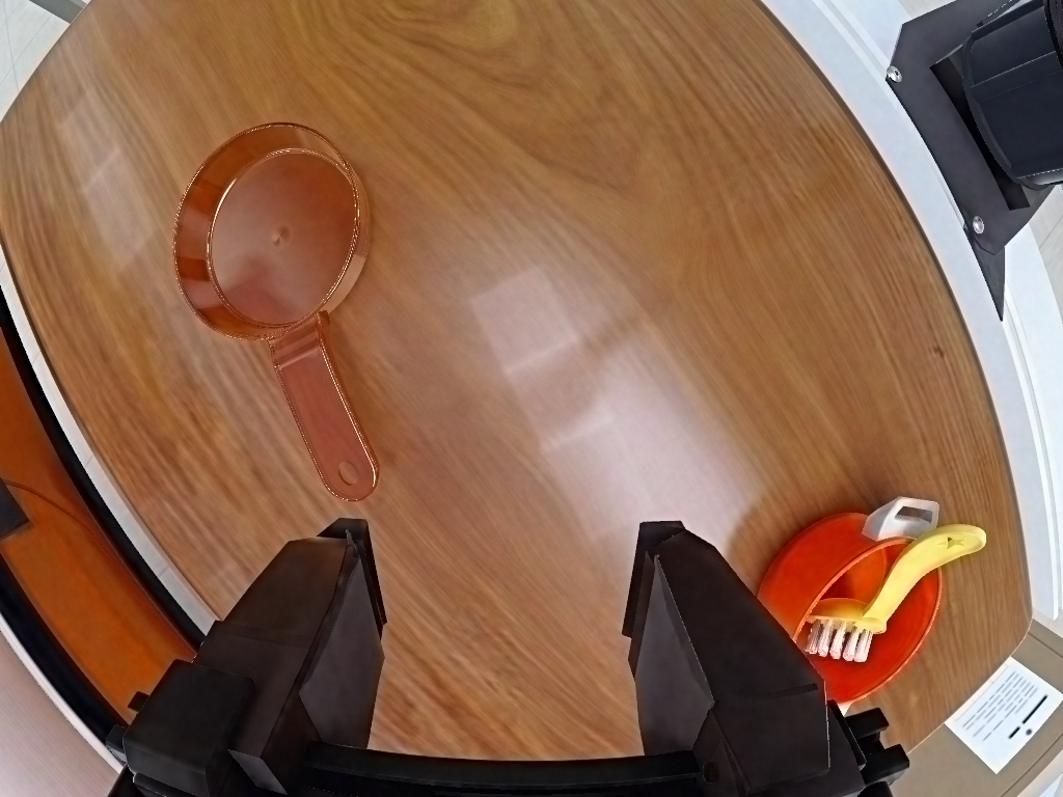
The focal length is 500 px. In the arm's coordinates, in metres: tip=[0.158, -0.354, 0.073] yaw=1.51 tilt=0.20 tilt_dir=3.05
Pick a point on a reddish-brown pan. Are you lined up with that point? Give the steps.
Reddish-brown pan: at (283, 250)
Spot straight below the gripper: (517, 440)
Gap right in the picture ≈ -0.094 m
Gap up in the picture ≈ 0.075 m
Picture right, in the arm's axes = (cos(yaw), sin(yaw)) = (cos(1.51), sin(1.51)) = (0.061, 0.998)
Picture up, in the arm's axes = (-sin(yaw), cos(yaw)) = (-0.998, 0.061)
Move = gap right × picture right + gap up × picture up = -0.094 × (0.061, 0.998) + 0.075 × (-0.998, 0.061) = (-0.081, -0.089) m
Goal = tip + move = (0.158, -0.354) + (-0.081, -0.089) = (0.077, -0.443) m
Distance to move = √((-0.081)² + (-0.089)²) = 0.120 m
Lined up (within 0.02 m)? 0.120 ≥ 0.02, so no
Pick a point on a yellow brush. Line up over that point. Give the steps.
Yellow brush: at (857, 612)
Spot straight below the gripper: (517, 440)
Gap right in the picture ≈ 0.143 m
Gap up in the picture ≈ -0.070 m
Picture right, in the arm's axes = (cos(yaw), sin(yaw)) = (cos(1.51), sin(1.51)) = (0.061, 0.998)
Picture up, in the arm's axes = (-sin(yaw), cos(yaw)) = (-0.998, 0.061)
Move = gap right × picture right + gap up × picture up = 0.143 × (0.061, 0.998) + (-0.070) × (-0.998, 0.061) = (0.079, 0.138) m
Goal = tip + move = (0.158, -0.354) + (0.079, 0.138) = (0.237, -0.216) m
Distance to move = √(0.079² + 0.138²) = 0.159 m
Already lined up (within 0.02 m)? 0.159 ≥ 0.02, so no
